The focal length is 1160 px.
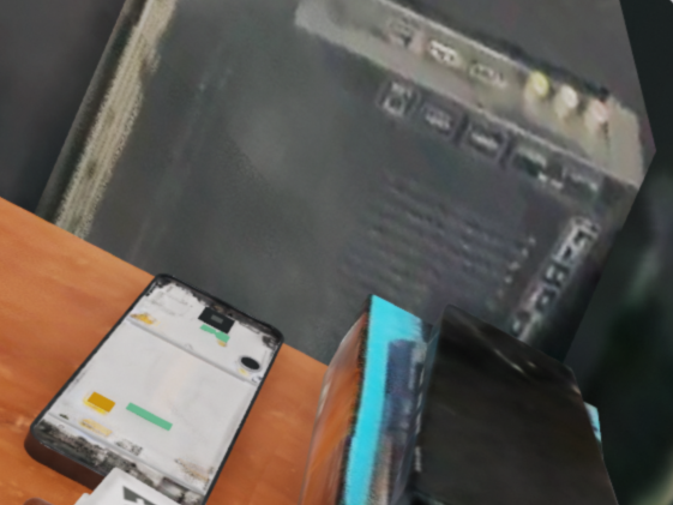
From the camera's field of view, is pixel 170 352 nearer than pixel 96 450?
No

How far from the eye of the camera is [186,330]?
0.494 metres

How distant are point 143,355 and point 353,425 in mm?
103

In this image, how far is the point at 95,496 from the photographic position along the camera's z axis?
0.295 metres

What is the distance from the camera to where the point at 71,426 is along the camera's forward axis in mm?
399

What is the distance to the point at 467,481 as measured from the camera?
1.220ft

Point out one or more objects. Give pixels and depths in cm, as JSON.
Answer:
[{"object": "black rectangular slab", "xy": [532, 457], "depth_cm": 40.7}, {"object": "opened phone chassis", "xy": [174, 361], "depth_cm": 46.8}]

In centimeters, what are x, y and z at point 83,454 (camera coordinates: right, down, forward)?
(-8.6, 6.9, 39.0)

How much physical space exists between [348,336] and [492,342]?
0.064 metres

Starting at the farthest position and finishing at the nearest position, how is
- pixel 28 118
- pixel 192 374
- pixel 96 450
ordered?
pixel 28 118 > pixel 192 374 > pixel 96 450

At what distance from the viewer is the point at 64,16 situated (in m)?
0.538

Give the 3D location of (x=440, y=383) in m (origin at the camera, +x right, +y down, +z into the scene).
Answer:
(0.038, 0.048, 0.425)

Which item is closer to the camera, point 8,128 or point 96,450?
point 96,450

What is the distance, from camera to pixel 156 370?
45.6 centimetres

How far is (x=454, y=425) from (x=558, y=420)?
0.061 metres

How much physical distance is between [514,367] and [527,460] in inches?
2.74

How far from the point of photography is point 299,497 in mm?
433

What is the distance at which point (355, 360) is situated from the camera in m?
0.455
